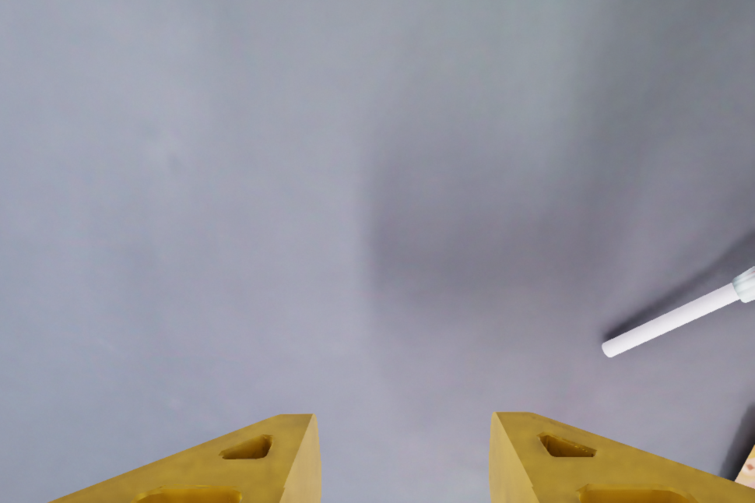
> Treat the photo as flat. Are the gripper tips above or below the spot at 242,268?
below
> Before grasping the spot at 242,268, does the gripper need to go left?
yes
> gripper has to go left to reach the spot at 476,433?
no
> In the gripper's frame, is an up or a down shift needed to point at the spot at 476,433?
down
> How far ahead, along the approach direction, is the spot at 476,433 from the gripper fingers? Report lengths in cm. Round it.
6 cm
